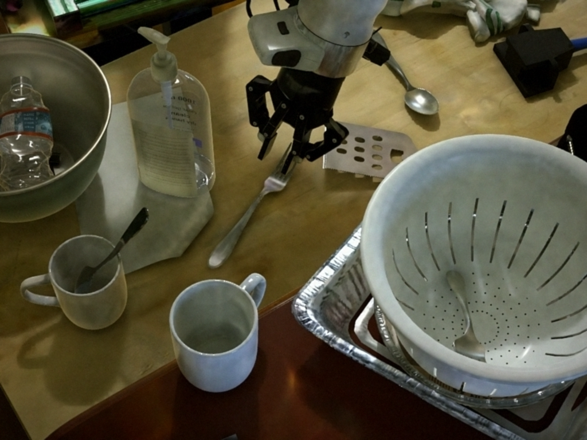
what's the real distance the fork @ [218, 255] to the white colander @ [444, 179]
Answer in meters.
About 0.38 m.
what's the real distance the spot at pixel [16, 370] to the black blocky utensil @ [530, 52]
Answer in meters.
About 0.82 m.
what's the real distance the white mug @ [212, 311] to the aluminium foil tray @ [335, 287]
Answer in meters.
About 0.13 m.
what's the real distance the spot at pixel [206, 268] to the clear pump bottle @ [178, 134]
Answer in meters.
About 0.18 m.
